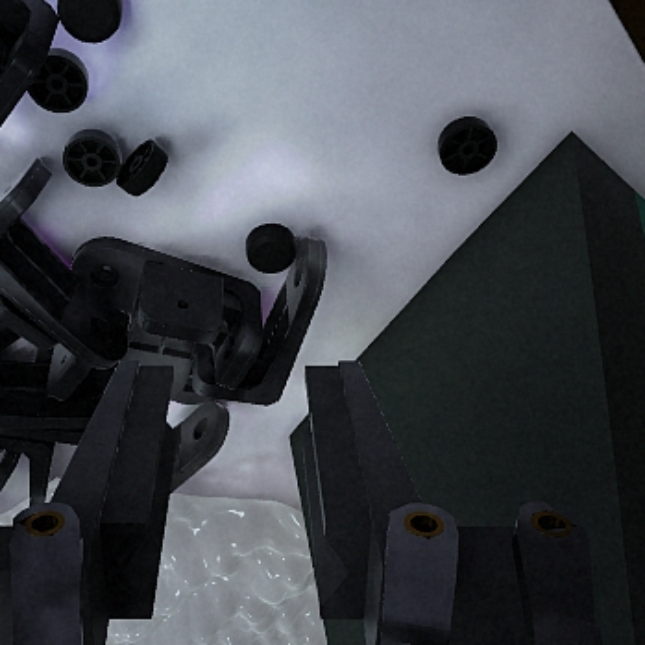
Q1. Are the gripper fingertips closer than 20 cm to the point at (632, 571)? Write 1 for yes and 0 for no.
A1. 1

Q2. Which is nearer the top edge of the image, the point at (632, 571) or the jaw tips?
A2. The jaw tips.

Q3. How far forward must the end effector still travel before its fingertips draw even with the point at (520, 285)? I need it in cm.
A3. 15.0 cm.

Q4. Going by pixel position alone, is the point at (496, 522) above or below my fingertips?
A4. Below.

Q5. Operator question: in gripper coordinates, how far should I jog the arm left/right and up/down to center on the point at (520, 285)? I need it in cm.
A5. Right: 11.3 cm / down: 3.0 cm.

